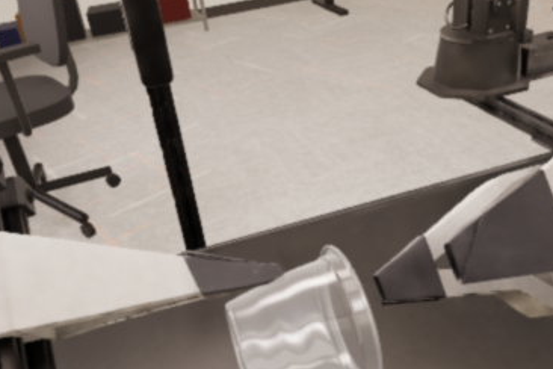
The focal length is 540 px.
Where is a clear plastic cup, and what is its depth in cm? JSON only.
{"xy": [289, 328], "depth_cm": 14.4}
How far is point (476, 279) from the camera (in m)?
0.139
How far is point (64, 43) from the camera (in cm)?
175.5
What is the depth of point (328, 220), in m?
0.543
